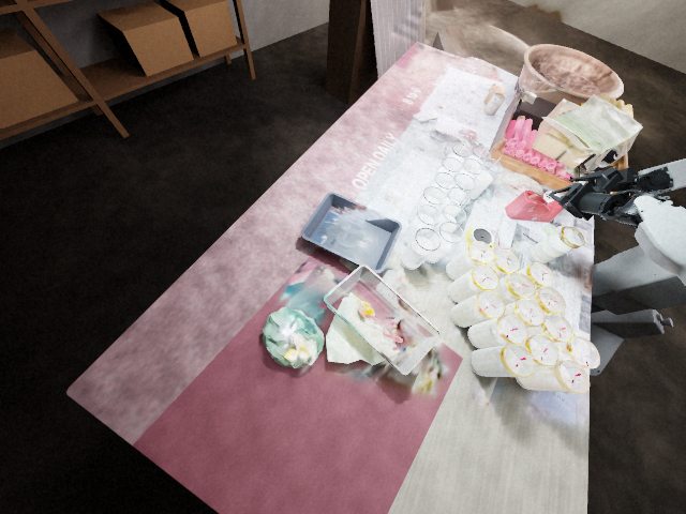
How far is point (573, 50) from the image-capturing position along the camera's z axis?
143.1 cm

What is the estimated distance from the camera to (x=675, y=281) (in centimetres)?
77.5

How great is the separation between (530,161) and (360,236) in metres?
0.903

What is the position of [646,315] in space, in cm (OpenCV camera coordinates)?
(132.8, 25.5, 102.8)

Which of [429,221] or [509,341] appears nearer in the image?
[509,341]

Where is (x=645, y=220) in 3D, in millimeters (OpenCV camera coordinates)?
(689, -84, 536)

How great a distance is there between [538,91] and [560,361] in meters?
1.450

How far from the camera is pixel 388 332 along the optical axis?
0.731 meters

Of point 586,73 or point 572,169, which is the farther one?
point 586,73

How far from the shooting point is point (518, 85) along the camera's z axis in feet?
4.626

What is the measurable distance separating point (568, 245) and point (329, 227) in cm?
81.9

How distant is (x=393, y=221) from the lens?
34.01 inches

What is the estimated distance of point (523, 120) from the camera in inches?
44.77

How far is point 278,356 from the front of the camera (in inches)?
25.12

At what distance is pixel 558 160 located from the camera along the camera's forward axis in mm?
1057

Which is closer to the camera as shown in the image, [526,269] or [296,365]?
[296,365]

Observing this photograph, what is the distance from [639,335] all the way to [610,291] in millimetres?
418
